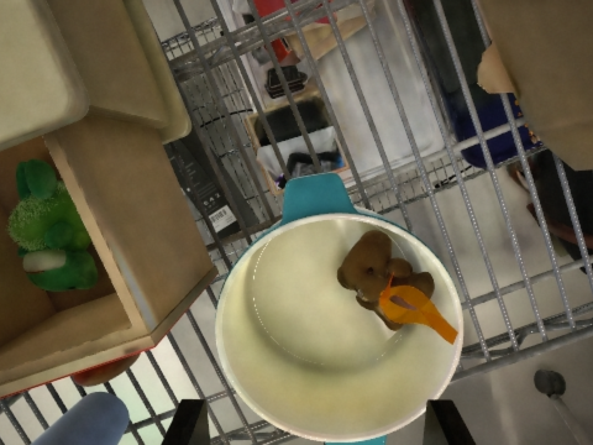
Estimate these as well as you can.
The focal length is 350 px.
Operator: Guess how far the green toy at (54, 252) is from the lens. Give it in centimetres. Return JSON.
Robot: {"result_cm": 19.9}
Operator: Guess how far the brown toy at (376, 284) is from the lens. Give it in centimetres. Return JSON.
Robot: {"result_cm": 20.1}
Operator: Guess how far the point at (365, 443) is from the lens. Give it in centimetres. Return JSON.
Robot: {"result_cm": 19.2}
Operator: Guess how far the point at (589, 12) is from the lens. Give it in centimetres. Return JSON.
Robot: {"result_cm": 15.9}
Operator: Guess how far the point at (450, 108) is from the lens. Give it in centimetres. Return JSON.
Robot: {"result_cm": 55.7}
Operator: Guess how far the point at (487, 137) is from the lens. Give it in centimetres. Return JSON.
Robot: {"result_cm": 21.7}
